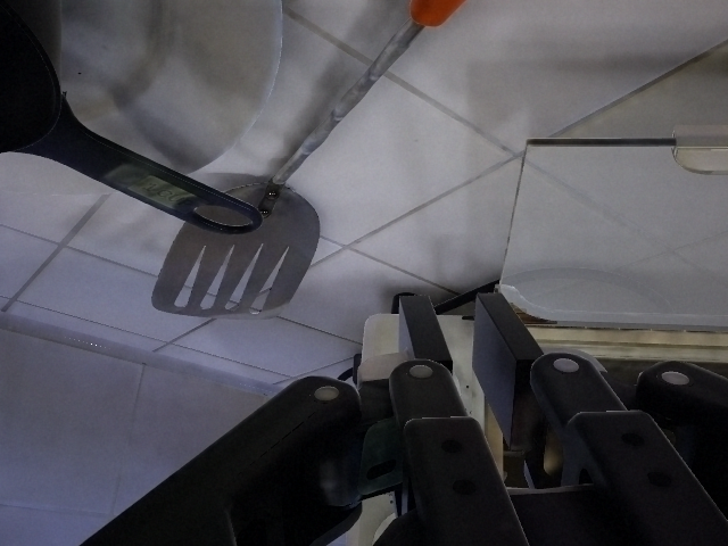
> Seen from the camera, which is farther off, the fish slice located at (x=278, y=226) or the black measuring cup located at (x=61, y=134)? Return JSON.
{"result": "fish slice"}
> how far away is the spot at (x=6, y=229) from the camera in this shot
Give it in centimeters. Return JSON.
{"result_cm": 35.4}
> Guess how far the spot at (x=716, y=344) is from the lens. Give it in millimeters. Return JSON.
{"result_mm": 335}
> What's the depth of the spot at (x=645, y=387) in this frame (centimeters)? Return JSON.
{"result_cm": 12.3}
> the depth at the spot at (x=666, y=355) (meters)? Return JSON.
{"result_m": 0.345}
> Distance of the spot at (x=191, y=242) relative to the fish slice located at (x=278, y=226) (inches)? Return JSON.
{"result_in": 1.5}
